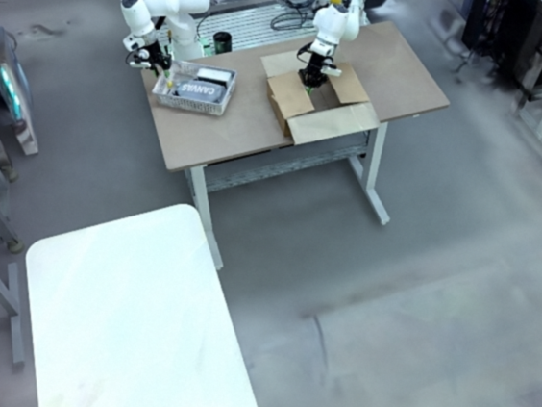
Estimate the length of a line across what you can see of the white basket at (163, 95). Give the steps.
Actual size: about 30.3 cm
Opposite edges: (157, 80), (231, 93)
Size in the image = sqrt((231 - 157)^2 + (93 - 80)^2) = 75 px
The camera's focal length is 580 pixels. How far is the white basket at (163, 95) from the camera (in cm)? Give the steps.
Depth = focal length * actual size / size in the image = 580 * 30.3 / 75 = 234.3 cm
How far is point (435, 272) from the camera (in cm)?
294.9
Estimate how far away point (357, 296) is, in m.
2.859
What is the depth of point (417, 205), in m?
3.204
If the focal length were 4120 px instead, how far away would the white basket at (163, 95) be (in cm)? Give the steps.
Depth = focal length * actual size / size in the image = 4120 * 30.3 / 75 = 1664.5 cm
